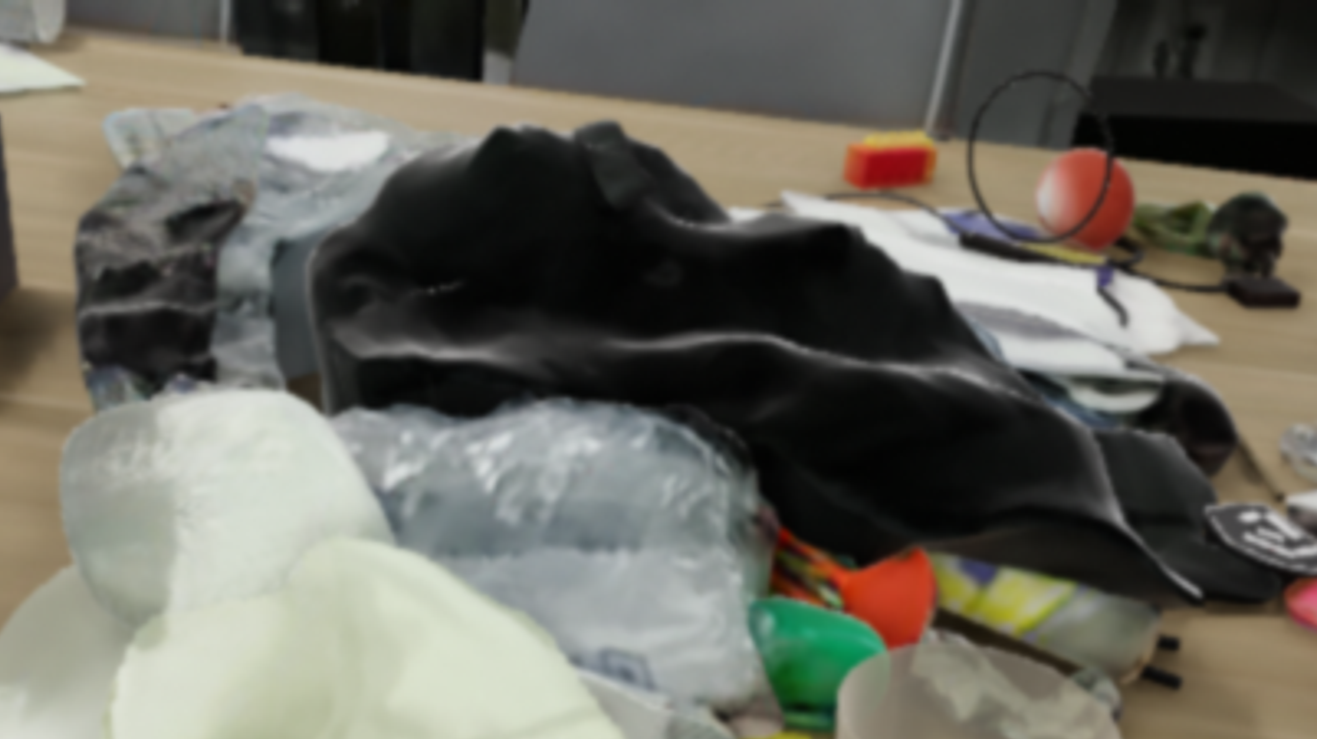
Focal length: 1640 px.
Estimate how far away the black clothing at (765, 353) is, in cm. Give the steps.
Real size ≈ 47.2 cm
Edge pixels: (329, 230), (1204, 478)
Size in the image = √((1204 − 329)² + (478 − 230)²) = 909 px
Distance = focal length × real size ÷ size in the image = 1640 × 47.2 ÷ 909 = 85.2 cm
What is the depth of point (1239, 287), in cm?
119.0
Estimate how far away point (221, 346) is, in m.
0.836
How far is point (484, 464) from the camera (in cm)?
68.9
